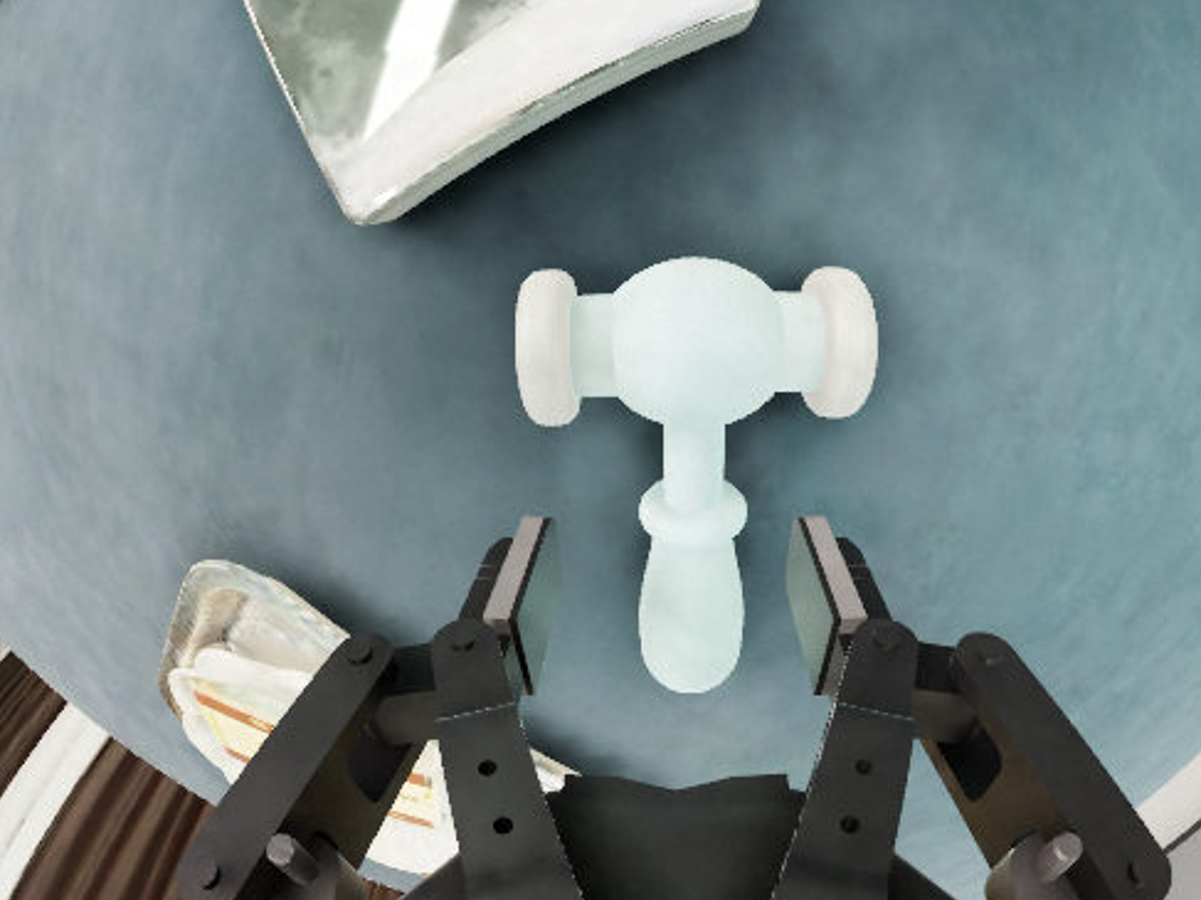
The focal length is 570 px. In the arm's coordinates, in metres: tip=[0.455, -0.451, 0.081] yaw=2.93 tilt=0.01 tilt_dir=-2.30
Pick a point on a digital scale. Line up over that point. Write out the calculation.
Digital scale: at (427, 35)
Going straight down, the gripper lands at: (673, 546)
Offset right in the image ≈ -0.051 m
Offset up in the image ≈ 0.120 m
Image right, in the arm's axes = (cos(yaw), sin(yaw)) = (cos(2.93), sin(2.93)) = (-0.978, 0.210)
Image up, in the arm's axes = (-sin(yaw), cos(yaw)) = (-0.210, -0.978)
Move = offset right × image right + offset up × image up = -0.051 × (-0.978, 0.210) + 0.120 × (-0.210, -0.978) = (0.025, -0.128) m
Target = tip + move = (0.455, -0.451) + (0.025, -0.128) = (0.480, -0.579) m
Distance to move = √(0.025² + (-0.128)²) = 0.130 m
Already lined up (within 0.02 m)? 0.130 ≥ 0.02, so no
